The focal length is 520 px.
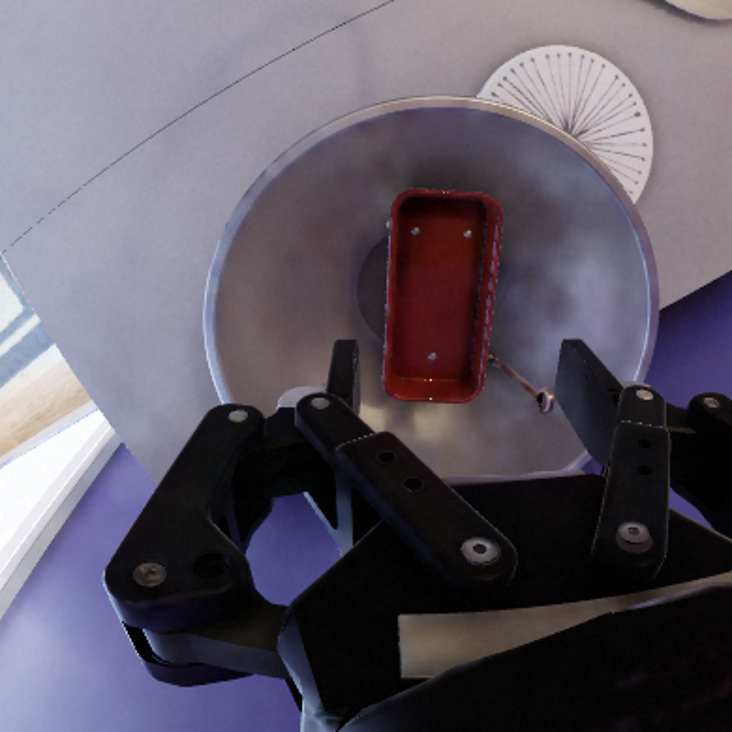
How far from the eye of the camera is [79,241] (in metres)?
0.266

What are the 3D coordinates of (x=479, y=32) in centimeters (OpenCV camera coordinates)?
(5.6, -16.5, 21.6)

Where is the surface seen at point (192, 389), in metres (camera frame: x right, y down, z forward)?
(-0.106, 0.016, 0.305)

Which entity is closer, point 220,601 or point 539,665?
point 539,665

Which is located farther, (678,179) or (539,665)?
(678,179)

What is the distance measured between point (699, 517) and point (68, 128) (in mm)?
370

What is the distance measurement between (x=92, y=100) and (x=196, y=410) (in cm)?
19.4

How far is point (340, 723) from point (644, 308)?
20.7cm

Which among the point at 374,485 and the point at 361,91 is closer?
the point at 374,485

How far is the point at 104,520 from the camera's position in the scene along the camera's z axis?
1.695 ft

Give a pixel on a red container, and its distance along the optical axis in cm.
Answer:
(427, 312), 25.0 cm

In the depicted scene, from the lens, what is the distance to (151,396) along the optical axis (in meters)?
0.309

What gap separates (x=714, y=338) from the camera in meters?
0.260

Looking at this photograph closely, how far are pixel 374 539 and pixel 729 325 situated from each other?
0.284 m

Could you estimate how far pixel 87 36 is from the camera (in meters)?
0.215

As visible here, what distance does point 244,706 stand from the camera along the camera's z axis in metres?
0.220

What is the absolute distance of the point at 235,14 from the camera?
0.213 meters

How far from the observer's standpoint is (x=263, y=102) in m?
0.234
